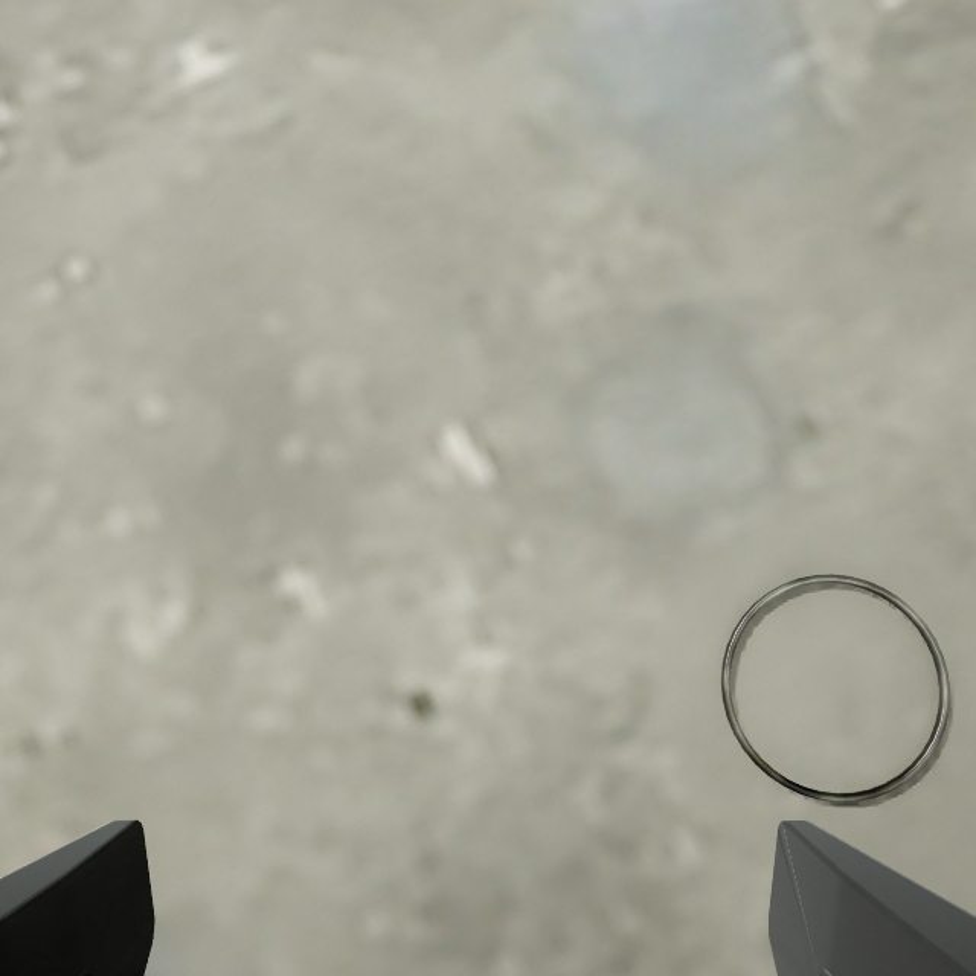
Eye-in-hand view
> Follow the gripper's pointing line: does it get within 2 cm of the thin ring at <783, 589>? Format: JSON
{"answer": false}
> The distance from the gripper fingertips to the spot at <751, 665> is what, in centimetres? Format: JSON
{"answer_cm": 8.2}
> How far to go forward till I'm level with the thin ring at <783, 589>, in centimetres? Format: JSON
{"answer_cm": 6.9}
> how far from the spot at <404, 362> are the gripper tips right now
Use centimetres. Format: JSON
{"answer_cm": 10.1}
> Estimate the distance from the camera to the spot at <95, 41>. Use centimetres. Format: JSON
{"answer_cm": 19.6}
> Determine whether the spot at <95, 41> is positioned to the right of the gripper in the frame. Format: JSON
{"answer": false}
